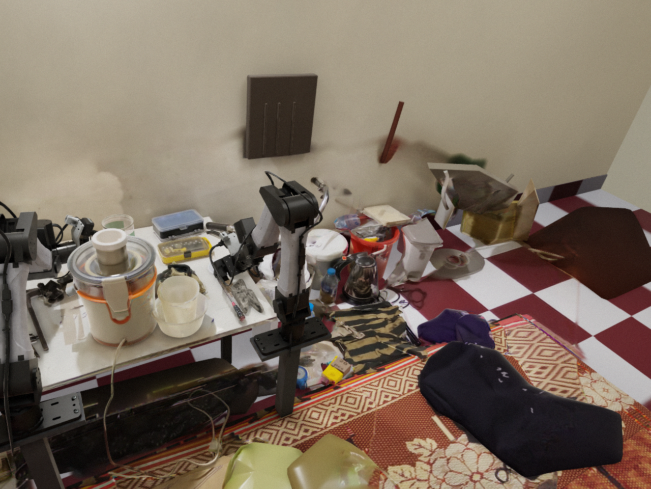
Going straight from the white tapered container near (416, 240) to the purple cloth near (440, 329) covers 42 cm.
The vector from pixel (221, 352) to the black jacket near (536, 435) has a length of 104 cm.
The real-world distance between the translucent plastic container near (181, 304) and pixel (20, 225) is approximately 39 cm.
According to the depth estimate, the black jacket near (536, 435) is 140 cm from the camera.
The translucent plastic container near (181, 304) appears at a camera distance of 116 cm.
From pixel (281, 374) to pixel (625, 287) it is 187 cm.
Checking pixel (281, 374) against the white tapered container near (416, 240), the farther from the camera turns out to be the white tapered container near (416, 240).
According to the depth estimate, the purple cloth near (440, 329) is 175 cm from the camera.
